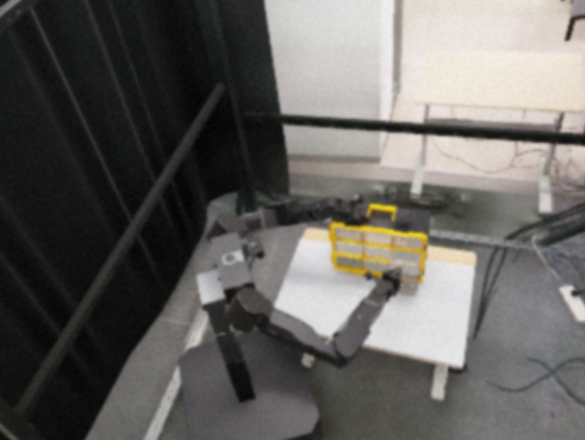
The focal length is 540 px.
Input: does the point at (243, 434) sit closer to the lens than the point at (150, 357) does
True or false?
Output: True.
Input: Quick sanity check: the point at (350, 33) more than 100 centimetres out from the camera? True or false?
Output: True.
Input: Is it the point at (326, 386) or the point at (24, 338) that's farther from the camera?
Output: The point at (326, 386), by depth.
Input: the point at (5, 111) further than 130 centimetres from cam
True or false?
Output: True.
Input: how far is the point at (326, 386) from the point at (243, 434) in real life
Output: About 57 centimetres.
Input: how far the point at (5, 111) from the point at (24, 338)
Output: Around 96 centimetres.
Input: Find the depth of the point at (523, 80).
Output: Its depth is about 326 centimetres.
Input: I'm wondering how far the point at (350, 33) is from the point at (523, 80).
Output: Roughly 101 centimetres in a straight line.
